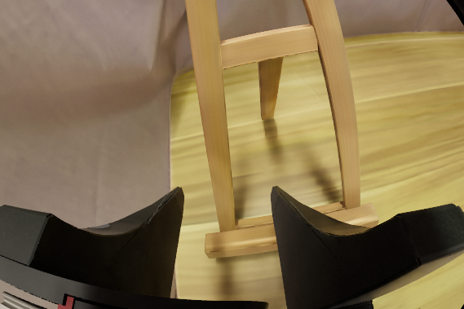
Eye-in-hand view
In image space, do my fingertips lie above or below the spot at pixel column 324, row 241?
Above
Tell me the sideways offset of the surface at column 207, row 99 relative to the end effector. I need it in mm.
left by 13
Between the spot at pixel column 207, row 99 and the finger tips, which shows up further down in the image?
The finger tips
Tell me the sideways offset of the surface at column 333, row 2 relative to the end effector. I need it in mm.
right by 63
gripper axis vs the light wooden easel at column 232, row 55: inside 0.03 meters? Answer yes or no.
No
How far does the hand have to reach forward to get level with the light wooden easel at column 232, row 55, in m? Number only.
0.056
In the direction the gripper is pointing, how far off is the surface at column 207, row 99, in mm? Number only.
50
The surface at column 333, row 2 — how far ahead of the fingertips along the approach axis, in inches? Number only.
2.4
